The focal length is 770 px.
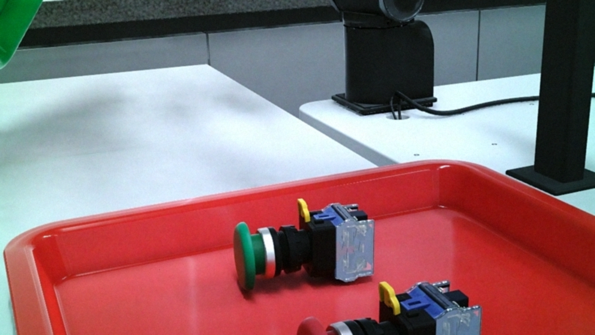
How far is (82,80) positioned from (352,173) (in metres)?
0.601

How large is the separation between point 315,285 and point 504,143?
1.117 feet

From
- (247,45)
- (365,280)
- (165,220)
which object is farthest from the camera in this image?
(247,45)

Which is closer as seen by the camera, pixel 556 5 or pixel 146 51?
pixel 556 5

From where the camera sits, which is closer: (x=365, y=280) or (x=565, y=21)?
(x=365, y=280)

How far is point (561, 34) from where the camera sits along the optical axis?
569 mm

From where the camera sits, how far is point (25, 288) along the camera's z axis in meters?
0.374

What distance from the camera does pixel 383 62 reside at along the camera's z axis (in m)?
0.810

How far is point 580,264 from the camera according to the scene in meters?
0.430

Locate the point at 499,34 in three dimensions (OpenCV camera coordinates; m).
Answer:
(0.366, -0.241, 1.392)

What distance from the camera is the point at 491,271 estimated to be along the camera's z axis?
1.455ft

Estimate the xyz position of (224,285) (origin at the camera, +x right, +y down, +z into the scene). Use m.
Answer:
(-0.041, 0.067, 0.435)

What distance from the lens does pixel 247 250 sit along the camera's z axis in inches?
15.95

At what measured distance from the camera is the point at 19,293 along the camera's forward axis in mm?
369

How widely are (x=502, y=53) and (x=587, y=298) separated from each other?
105.7 centimetres

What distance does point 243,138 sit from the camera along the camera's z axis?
2.415 feet

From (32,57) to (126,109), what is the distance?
0.322 meters
